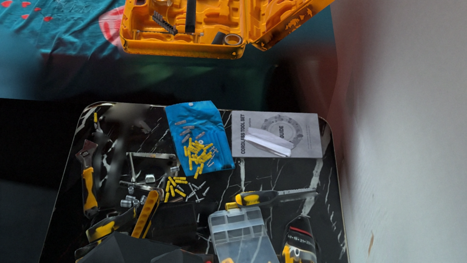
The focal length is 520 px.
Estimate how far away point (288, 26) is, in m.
1.131
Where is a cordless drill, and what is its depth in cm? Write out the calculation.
Pixel: (297, 244)
Edges: (282, 239), (313, 239)
Size in pixels = 313 - 282 = 31 px
True size ≈ 5.3 cm
Depth = focal length × true size / size in pixels = 520 × 5.3 / 31 = 88.9 cm
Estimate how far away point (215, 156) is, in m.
1.014
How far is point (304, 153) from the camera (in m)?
1.042
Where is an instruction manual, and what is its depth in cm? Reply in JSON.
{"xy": [304, 138], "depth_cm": 106.5}
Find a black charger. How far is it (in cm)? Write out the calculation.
Pixel: (174, 213)
Edges: (150, 220), (196, 215)
Size in pixels = √((196 - 150)² + (220 - 215)²) = 46 px
True size ≈ 7.8 cm
Depth = focal length × true size / size in pixels = 520 × 7.8 / 46 = 88.2 cm
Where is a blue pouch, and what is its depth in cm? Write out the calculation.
Pixel: (204, 114)
Edges: (173, 144), (225, 131)
Size in pixels = √((225 - 173)² + (144 - 131)²) = 54 px
True size ≈ 10.7 cm
Depth = focal length × true size / size in pixels = 520 × 10.7 / 54 = 103.0 cm
